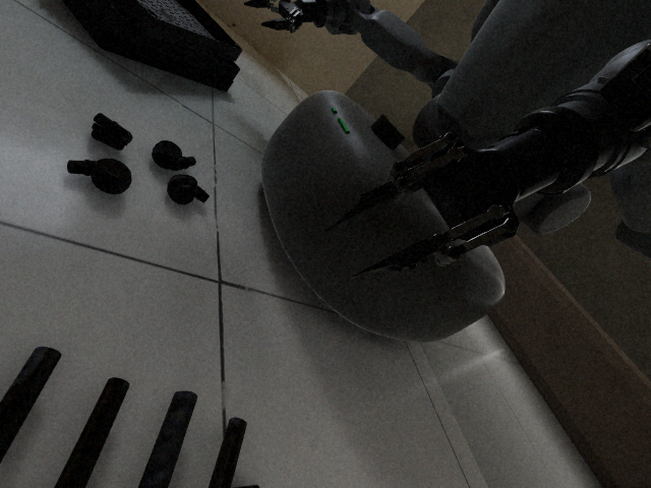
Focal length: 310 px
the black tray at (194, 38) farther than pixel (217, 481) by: 44.4 cm
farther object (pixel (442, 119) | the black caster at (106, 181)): Pixel (442, 119)
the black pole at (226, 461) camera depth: 25.8 cm
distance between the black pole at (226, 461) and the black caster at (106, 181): 33.1 cm
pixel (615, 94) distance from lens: 21.8 cm
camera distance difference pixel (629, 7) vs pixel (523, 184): 16.6 cm
